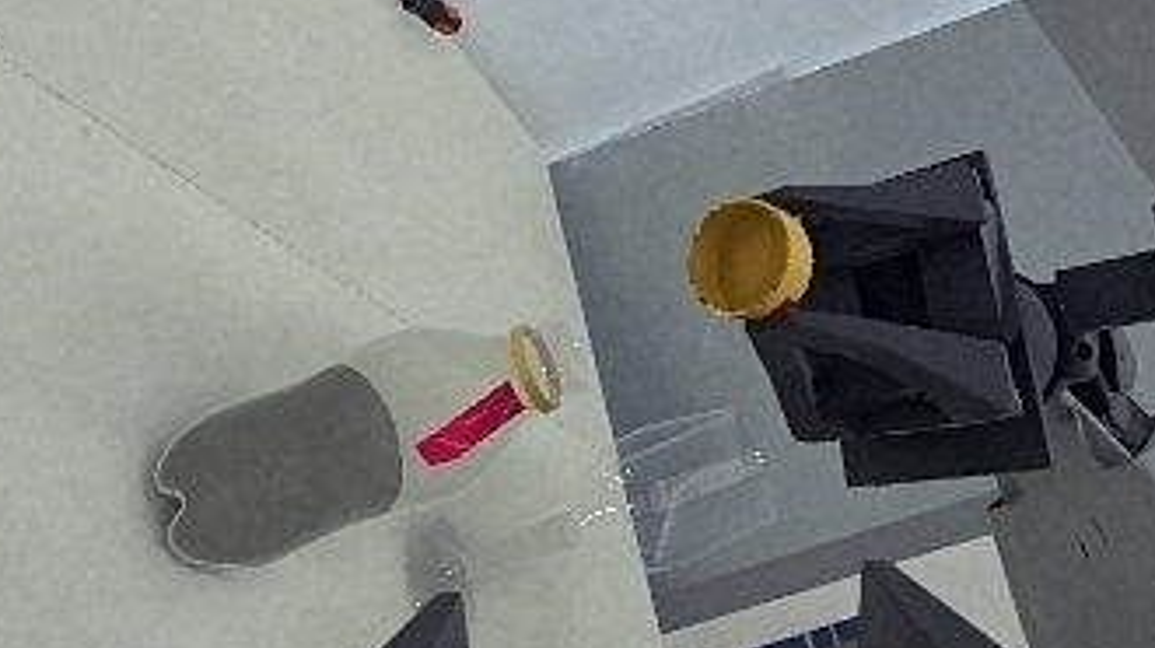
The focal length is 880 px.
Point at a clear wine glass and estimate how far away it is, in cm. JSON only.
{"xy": [666, 485], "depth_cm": 40.3}
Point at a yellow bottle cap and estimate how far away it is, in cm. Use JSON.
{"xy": [747, 281], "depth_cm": 22.6}
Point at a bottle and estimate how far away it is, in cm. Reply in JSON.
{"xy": [376, 450], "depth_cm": 27.7}
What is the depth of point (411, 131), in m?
0.674
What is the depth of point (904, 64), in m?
1.071
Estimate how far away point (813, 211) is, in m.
0.232
